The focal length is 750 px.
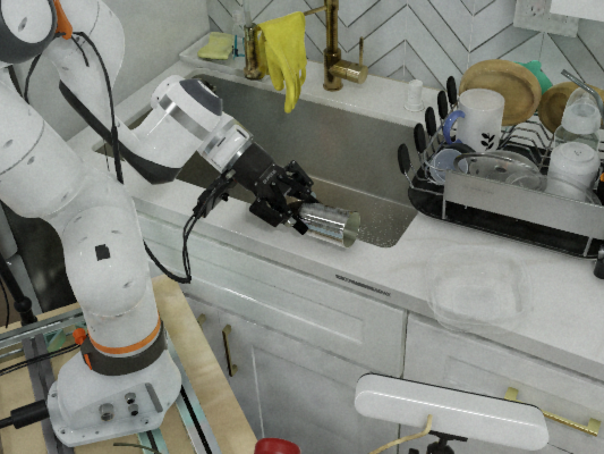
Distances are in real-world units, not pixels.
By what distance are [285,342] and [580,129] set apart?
68.8cm

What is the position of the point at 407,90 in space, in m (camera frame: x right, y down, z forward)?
(0.244, -0.316, 1.728)

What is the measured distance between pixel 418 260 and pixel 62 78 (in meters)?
0.648

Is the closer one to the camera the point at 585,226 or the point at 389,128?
the point at 585,226

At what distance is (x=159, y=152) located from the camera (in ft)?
3.876

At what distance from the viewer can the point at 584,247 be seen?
1.283 metres

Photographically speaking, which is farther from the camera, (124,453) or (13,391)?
(13,391)

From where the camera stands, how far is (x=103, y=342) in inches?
44.22

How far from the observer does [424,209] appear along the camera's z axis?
1.380m

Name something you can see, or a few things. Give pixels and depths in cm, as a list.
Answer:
- clear plastic container (477, 285): 123.4 cm
- round wooden plate (502, 77): 138.2 cm
- faucet (334, 73): 170.3 cm
- steel cup (334, 220): 126.4 cm
- dish rack (517, 216): 125.7 cm
- white mug (477, 134): 139.0 cm

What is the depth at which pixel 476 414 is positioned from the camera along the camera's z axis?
665 mm

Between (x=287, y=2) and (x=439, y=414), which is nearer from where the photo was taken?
(x=439, y=414)

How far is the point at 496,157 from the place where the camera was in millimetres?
1206

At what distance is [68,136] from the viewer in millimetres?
1624

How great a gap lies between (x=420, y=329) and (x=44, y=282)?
94.6 centimetres

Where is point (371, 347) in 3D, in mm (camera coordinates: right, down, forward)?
(128, 223, 1383)

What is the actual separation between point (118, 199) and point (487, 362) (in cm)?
65.2

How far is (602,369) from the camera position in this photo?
1.113 metres
